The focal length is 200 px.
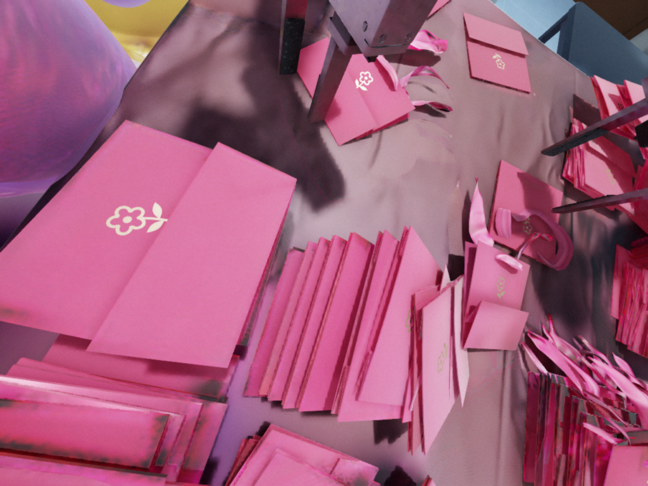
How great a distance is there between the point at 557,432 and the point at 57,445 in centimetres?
46.2

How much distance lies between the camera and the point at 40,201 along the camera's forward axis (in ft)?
0.604

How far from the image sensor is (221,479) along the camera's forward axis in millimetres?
187

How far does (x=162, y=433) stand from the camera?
11.7 cm

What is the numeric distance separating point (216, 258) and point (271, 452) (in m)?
0.156

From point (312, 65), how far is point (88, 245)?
1.006 feet

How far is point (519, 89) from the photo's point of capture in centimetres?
35.8

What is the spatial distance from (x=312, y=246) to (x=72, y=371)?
7.99 inches

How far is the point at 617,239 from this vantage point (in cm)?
36.9

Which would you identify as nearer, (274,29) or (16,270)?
(16,270)

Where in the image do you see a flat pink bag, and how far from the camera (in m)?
(497, 49), 0.360 m

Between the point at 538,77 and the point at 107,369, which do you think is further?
the point at 538,77

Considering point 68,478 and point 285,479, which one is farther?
point 285,479

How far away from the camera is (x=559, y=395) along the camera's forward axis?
24.8cm

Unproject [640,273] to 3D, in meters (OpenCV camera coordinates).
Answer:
(0.555, 0.054, 0.342)

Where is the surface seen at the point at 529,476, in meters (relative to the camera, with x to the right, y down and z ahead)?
(0.271, 0.309, 0.258)

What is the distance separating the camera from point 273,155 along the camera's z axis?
0.240m

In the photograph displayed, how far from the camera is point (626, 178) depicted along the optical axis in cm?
36.6
